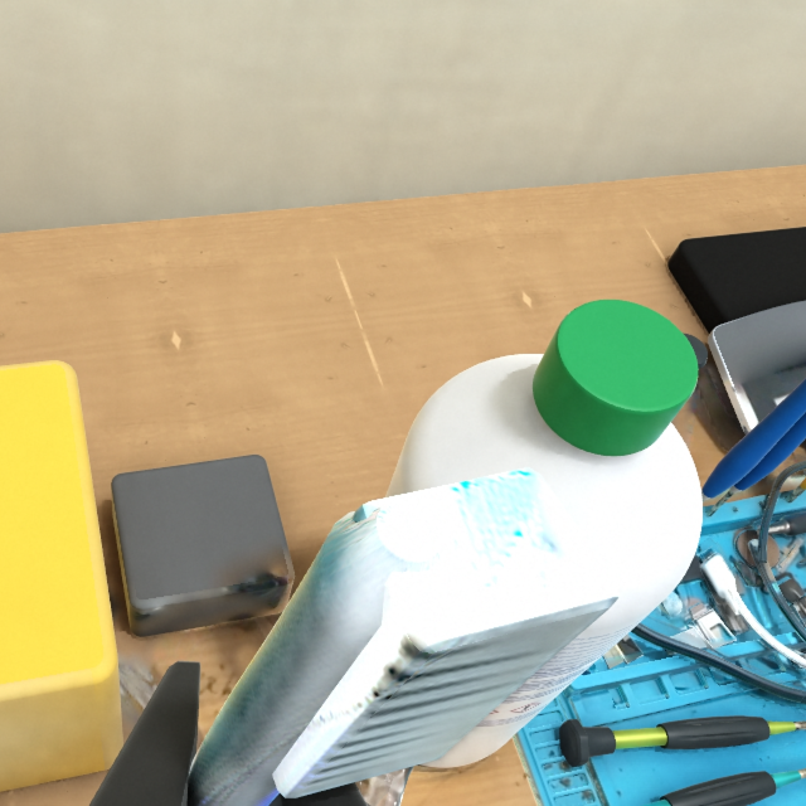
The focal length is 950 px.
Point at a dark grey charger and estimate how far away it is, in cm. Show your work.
Position in the image: (228, 552)
Edges: (118, 557), (284, 531)
Apparent span = √((284 − 118)² + (557 − 531)²) = 168 px
Actual span ≈ 6.8 cm
Depth = focal length × actual span / apparent span = 950 × 6.8 / 168 = 38.5 cm
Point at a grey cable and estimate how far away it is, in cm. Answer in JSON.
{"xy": [763, 539], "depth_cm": 43.8}
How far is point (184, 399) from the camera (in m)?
0.468
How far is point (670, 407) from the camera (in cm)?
20.8
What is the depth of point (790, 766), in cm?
39.4
